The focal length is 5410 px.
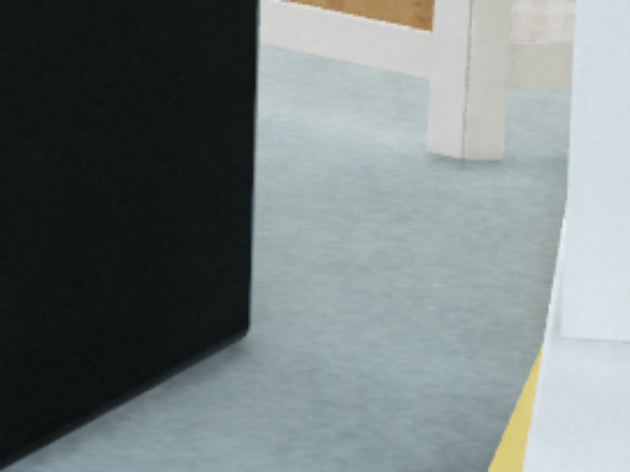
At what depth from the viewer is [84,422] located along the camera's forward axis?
3.041m

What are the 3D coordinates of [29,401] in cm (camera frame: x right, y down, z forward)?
(-15.8, 9.1, 298.0)

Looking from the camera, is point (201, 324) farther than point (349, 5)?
No

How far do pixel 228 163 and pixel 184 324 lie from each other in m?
0.097

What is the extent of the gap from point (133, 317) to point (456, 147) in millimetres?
538

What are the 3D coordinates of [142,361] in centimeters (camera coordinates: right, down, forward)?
(-9.8, 7.2, 308.4)

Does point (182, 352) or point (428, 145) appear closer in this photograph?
point (182, 352)

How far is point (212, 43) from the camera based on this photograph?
3088 mm

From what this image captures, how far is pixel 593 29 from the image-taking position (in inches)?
120.89

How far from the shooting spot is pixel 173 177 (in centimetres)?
307.6

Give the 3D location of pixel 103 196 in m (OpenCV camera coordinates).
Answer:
(-0.118, -0.022, 3.011)

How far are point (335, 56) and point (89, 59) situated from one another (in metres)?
0.641

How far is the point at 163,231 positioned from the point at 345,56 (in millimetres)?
538

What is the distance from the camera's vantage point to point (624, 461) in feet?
9.661

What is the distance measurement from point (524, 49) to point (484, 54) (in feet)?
0.086

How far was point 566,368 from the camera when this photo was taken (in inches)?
121.47

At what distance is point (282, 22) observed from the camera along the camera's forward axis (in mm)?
3614

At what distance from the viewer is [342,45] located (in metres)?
3.591

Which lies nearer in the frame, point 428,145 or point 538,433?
point 538,433

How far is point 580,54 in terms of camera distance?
121.10 inches

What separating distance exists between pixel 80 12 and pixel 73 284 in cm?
15.6
